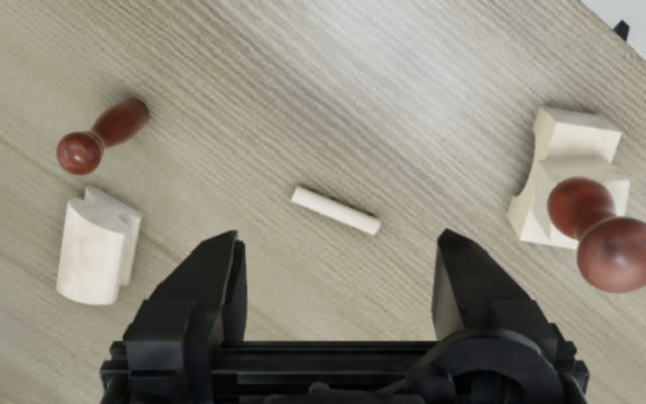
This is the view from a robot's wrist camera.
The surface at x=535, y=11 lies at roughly 0.28m from the camera.
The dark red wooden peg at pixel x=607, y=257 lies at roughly 0.20m from the camera.
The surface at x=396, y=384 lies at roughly 0.11m from the camera.
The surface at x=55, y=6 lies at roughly 0.29m from the camera.
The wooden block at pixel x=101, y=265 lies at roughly 0.31m from the camera.
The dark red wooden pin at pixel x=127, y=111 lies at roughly 0.29m from the camera.
